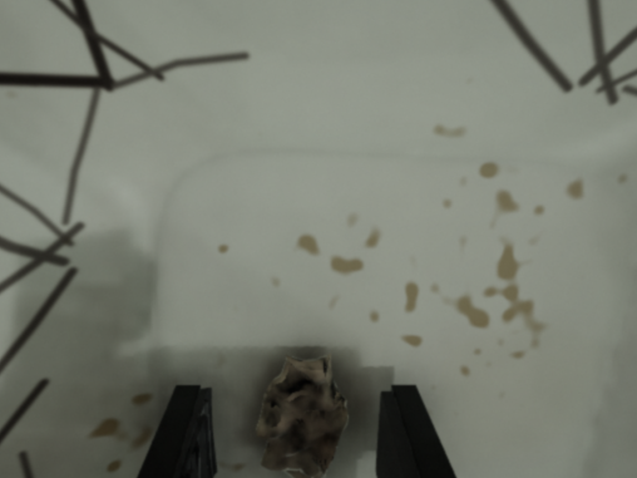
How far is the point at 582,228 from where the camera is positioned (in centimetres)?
12.9

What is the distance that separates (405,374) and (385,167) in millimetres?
60

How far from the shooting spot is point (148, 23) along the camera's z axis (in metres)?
0.10

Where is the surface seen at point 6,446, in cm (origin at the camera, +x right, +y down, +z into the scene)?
(-7.9, 5.2, 11.9)

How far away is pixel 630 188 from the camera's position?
12.6 cm

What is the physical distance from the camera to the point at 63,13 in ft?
0.30

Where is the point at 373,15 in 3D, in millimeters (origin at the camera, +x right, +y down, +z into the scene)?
(11, -45, 97)

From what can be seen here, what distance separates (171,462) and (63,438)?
45mm

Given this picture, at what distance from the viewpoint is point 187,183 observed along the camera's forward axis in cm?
12.0

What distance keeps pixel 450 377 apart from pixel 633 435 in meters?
0.06

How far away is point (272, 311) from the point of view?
13.2 cm

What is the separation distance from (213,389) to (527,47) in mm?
116

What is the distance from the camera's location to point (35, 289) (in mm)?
113

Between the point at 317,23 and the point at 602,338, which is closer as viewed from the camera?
the point at 317,23

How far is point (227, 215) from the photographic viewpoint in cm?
12.3

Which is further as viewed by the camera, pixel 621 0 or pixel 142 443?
pixel 142 443

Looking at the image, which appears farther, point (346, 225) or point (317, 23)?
point (346, 225)
